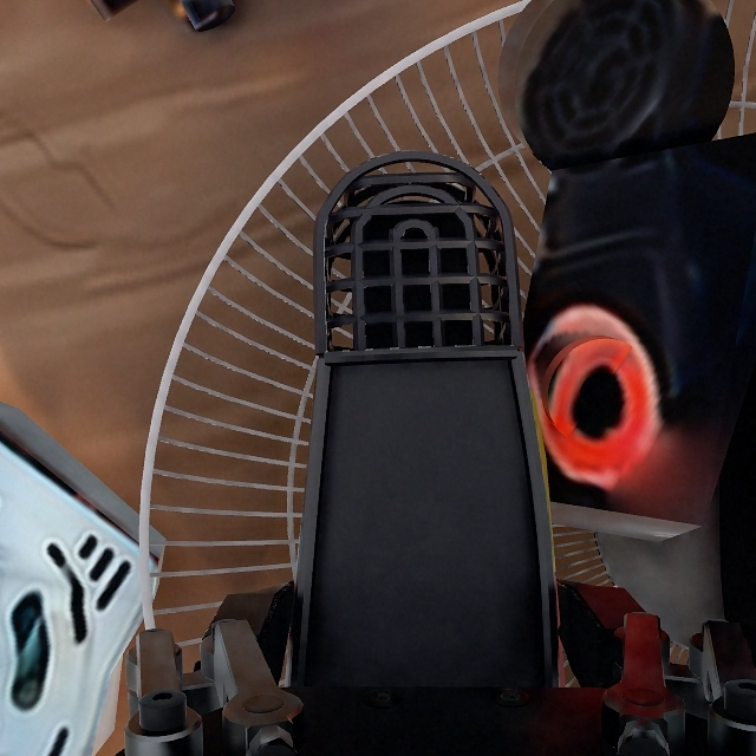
Query: Distance from the end of the fingers to the white wire basket seen at (417, 57), please.
Result: About 169 mm
